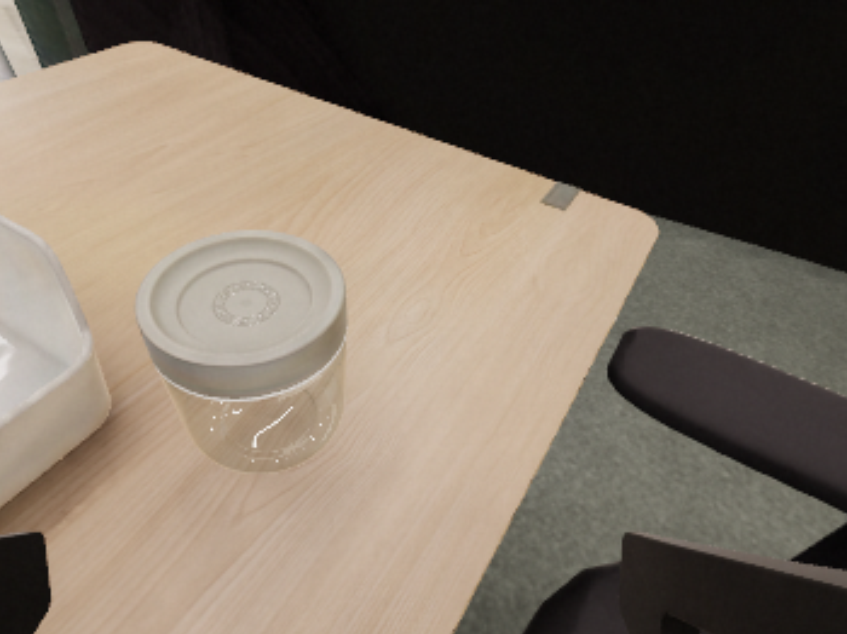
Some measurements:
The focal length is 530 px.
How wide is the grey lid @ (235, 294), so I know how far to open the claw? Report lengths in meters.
around 0.077 m
